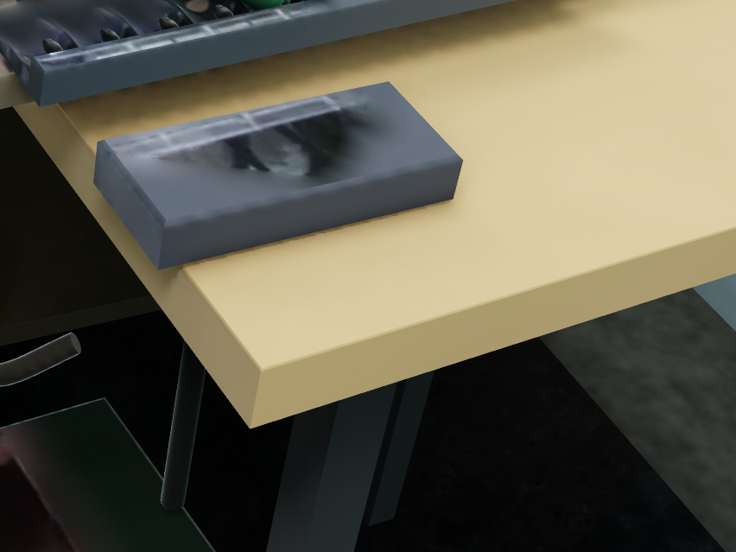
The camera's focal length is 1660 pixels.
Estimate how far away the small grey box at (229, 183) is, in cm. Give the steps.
Real size ≈ 13.2 cm
Opposite edges: (112, 208), (443, 139)
Size in pixels = sqrt((443 - 112)^2 + (208 - 139)^2) = 338 px
Distance from the camera = focal length * real size / size in pixels = 1660 * 13.2 / 338 = 64.8 cm
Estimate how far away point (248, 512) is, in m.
1.489
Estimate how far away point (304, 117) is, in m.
0.637
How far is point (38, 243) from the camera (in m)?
1.199
